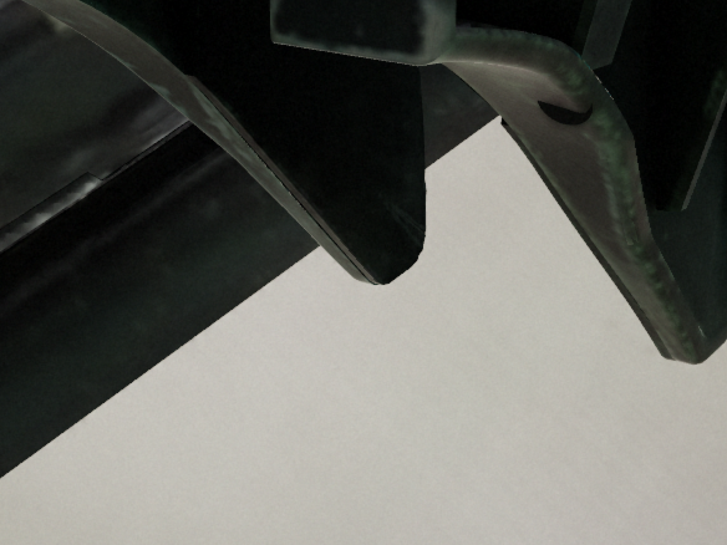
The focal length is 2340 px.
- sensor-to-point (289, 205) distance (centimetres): 35
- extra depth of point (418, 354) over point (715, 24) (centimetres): 21
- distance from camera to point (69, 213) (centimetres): 53
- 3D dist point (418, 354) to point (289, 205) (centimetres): 16
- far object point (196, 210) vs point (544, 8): point (196, 210)
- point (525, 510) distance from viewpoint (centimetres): 49
